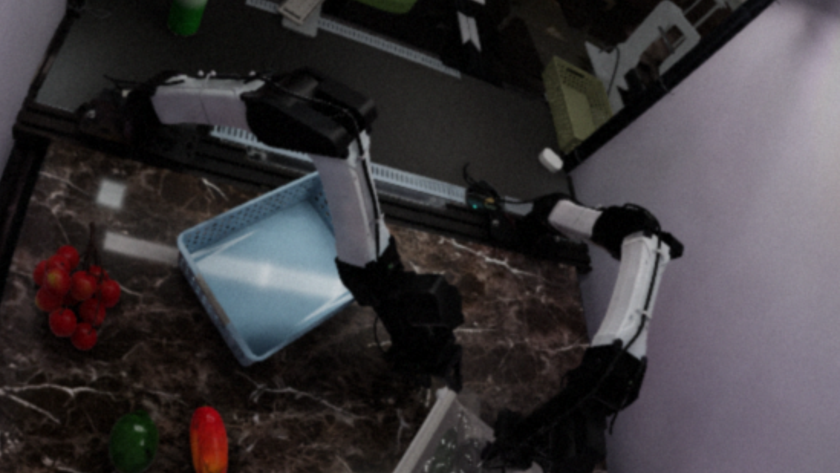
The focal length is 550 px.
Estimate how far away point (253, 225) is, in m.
0.887
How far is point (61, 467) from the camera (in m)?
0.566
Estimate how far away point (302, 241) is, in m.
0.917
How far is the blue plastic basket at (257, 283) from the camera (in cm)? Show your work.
Physical span ≈ 22.2 cm
Edges: (241, 204), (301, 335)
Span in the image = √((301 - 241)² + (335 - 204)²) = 144 px
Distance from the camera = focal length × physical span / span in the image = 550 × 22.2 / 144 = 84.8 cm
